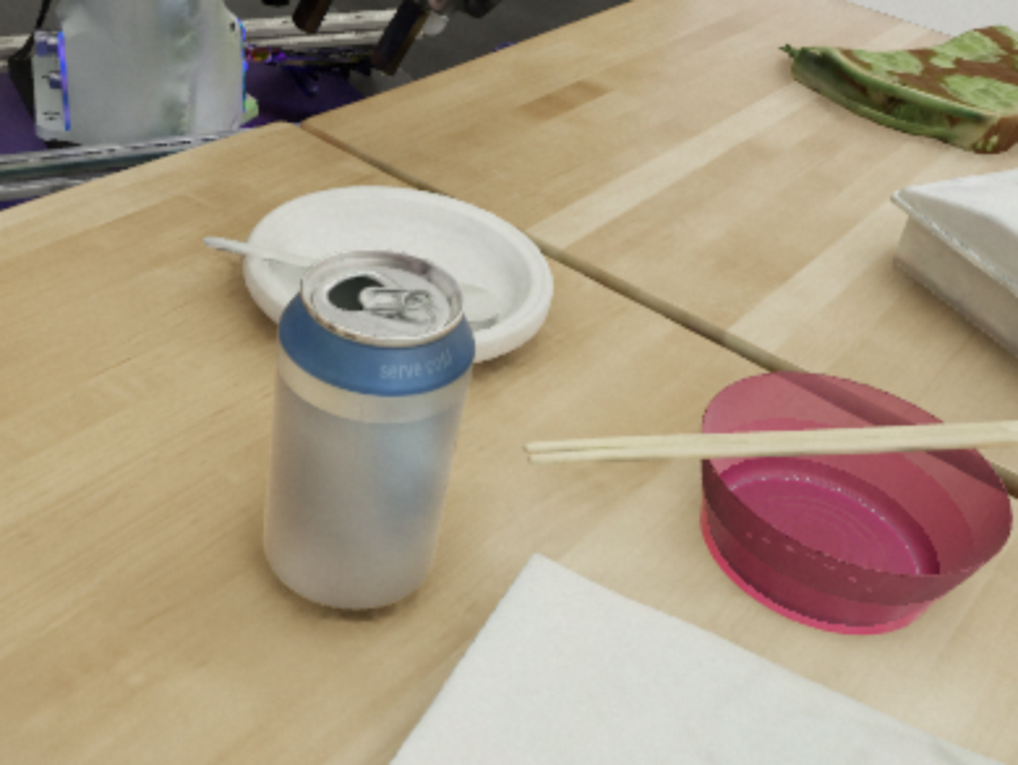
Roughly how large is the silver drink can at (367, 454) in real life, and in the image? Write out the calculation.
Physical size ≈ 12.8 cm
Opposite edges: (357, 608), (382, 248)
Size in the image = √((382 - 357)² + (608 - 248)²) = 361 px
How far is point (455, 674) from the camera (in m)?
0.37
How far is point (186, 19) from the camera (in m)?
0.86
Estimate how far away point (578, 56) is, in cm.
90.4
